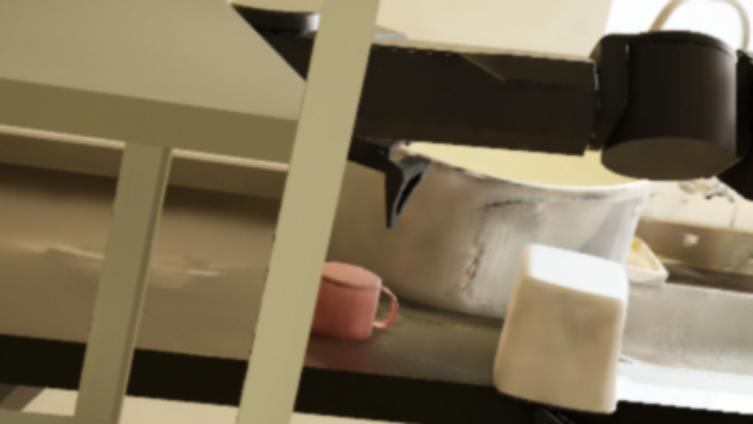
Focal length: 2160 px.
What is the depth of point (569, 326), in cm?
223.0
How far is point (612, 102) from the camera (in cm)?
190.0
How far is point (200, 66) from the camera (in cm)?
124.9
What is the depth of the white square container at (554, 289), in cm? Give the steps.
Real size ≈ 12.6 cm
Edge pixels: (505, 318), (620, 341)
Apparent size = √((620 - 505)² + (341 - 318)²) = 117 px
Distance = focal length · real size / apparent size = 2160 · 12.6 / 117 = 232.6 cm
